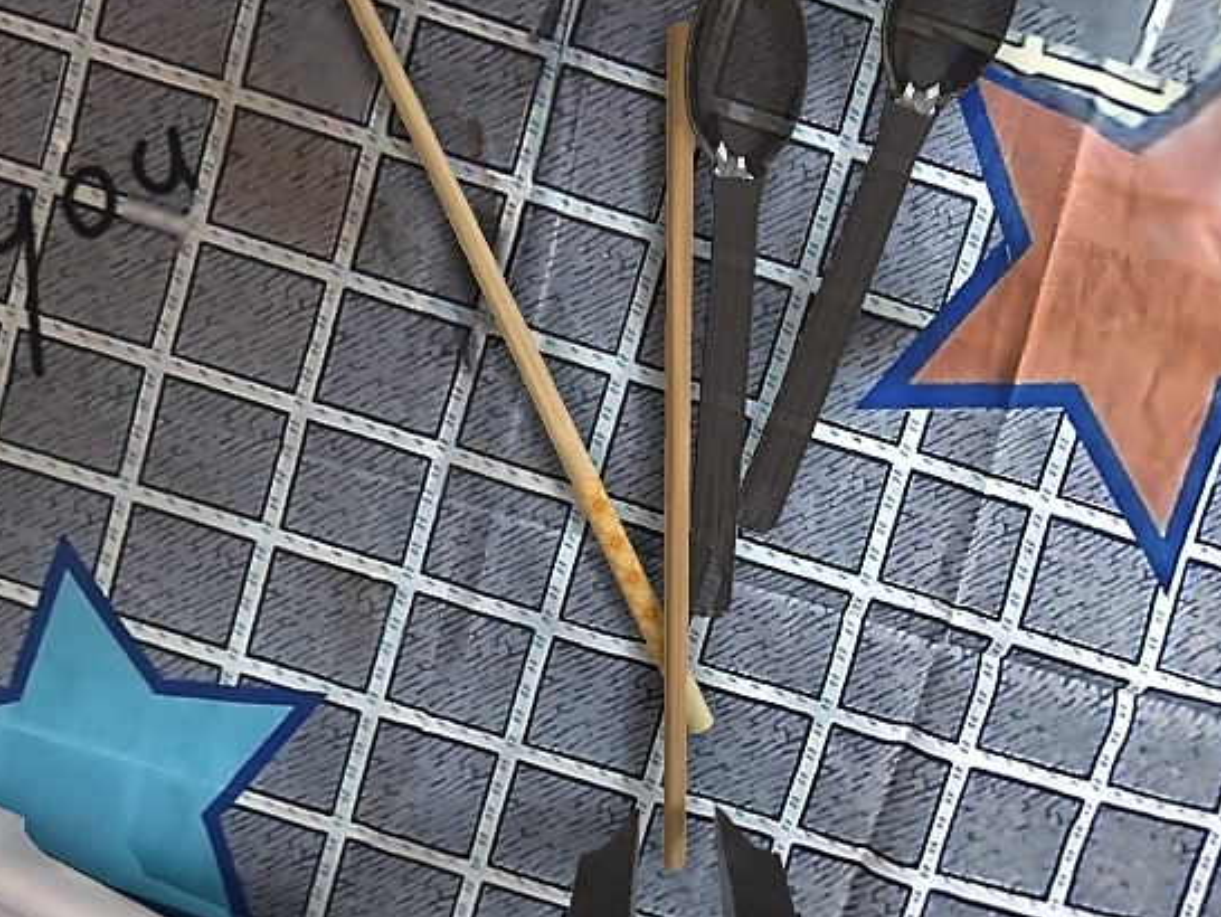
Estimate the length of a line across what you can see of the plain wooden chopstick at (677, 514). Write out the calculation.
Physical size ≈ 23.9 cm
Endpoints: (675, 869), (680, 22)
Size in the image = √((680 - 675)² + (869 - 22)²) = 847 px
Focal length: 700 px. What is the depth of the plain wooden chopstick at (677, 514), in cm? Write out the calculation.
Depth = focal length · physical size / size in the image = 700 · 23.9 / 847 = 19.8 cm
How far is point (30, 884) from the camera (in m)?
0.198
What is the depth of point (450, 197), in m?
0.199
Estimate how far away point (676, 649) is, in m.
0.199
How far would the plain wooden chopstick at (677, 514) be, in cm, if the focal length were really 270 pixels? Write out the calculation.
Depth = focal length · physical size / size in the image = 270 · 23.9 / 847 = 7.6 cm
